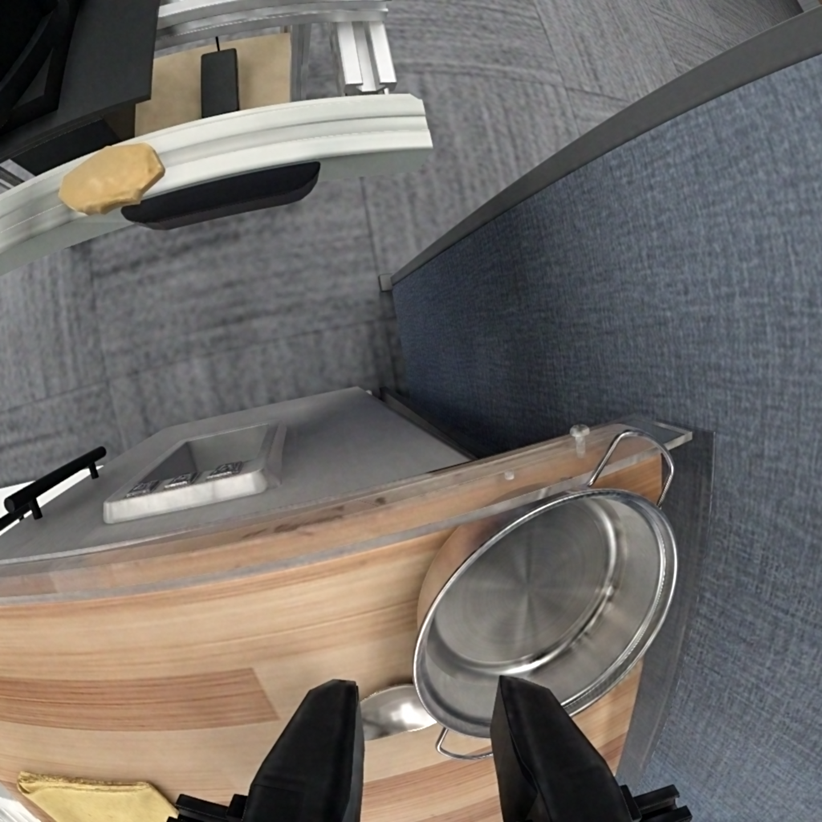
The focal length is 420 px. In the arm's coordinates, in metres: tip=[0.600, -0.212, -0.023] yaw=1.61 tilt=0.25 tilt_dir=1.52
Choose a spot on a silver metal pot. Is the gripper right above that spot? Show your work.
Silver metal pot: pixel (494, 589)
Going straight down, the gripper lands at: (414, 673)
Gap right in the picture ≈ 0.037 m
Gap up in the picture ≈ 0.006 m
Picture right, in the arm's axes = (cos(yaw), sin(yaw)) = (cos(1.61), sin(1.61)) = (-0.039, 0.999)
Picture up, in the arm's axes = (-sin(yaw), cos(yaw)) = (-0.999, -0.039)
Move = gap right × picture right + gap up × picture up = 0.037 × (-0.039, 0.999) + 0.006 × (-0.999, -0.039) = (-0.007, 0.037) m
New position = tip + move = (0.600, -0.212) + (-0.007, 0.037) = (0.593, -0.175) m
Distance to move = √((-0.007)² + 0.037²) = 0.038 m
Lined up (within 0.02 m)? 0.038 ≥ 0.02, so no
